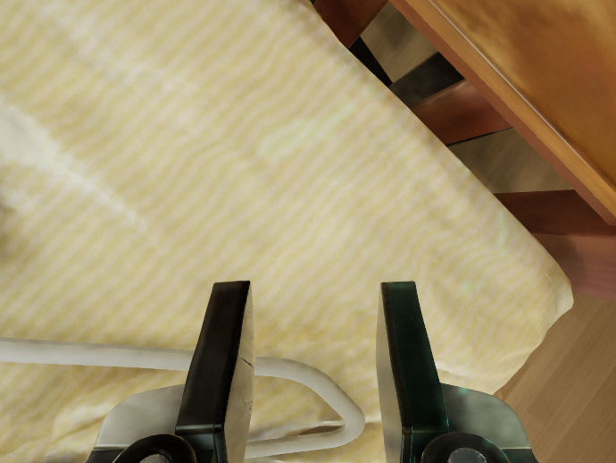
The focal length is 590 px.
Euclidean the point at (239, 378)–the point at (519, 421) (centimetres) = 4.4
the point at (327, 3)–the point at (207, 293) distance (centimetres) = 18.7
measured distance the point at (39, 108) to the point at (139, 24) (centimetres) = 6.3
the point at (207, 293)/the point at (327, 3) closer to camera = point at (207, 293)
measured depth of the point at (139, 24) (centimetres) = 29.3
